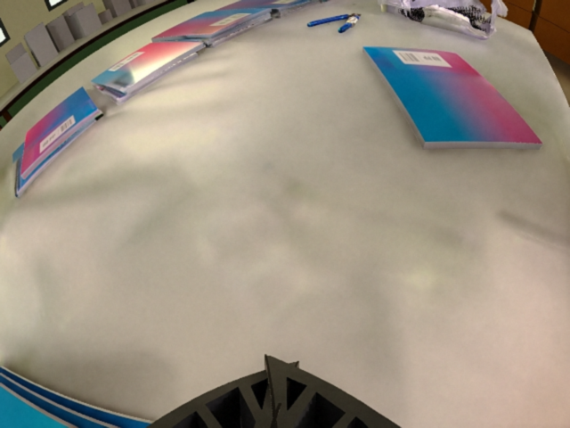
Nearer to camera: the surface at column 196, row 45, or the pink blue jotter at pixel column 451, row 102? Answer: The pink blue jotter at pixel column 451, row 102.
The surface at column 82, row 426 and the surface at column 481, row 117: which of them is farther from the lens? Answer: The surface at column 481, row 117.
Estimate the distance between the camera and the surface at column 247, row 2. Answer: Around 49.9 centimeters.
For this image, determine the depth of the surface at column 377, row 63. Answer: Around 25.5 centimeters.
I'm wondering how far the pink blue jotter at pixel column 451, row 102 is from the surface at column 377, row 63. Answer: Around 9.8 centimeters.
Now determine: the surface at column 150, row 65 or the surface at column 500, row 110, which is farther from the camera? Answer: The surface at column 150, row 65.
